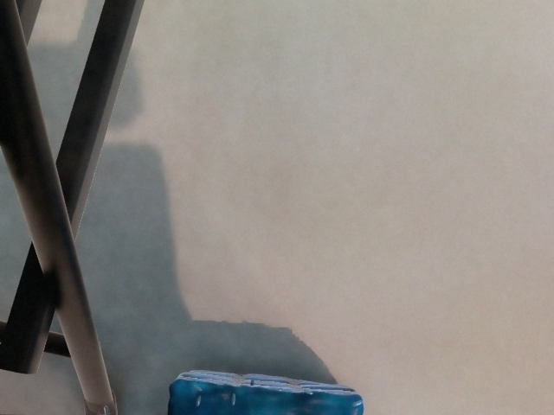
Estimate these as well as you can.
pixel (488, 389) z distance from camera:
26 cm
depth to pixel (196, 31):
29 cm
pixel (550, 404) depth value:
25 cm
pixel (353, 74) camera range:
28 cm
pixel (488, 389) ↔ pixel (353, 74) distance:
14 cm
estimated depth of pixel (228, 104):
28 cm
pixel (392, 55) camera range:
29 cm
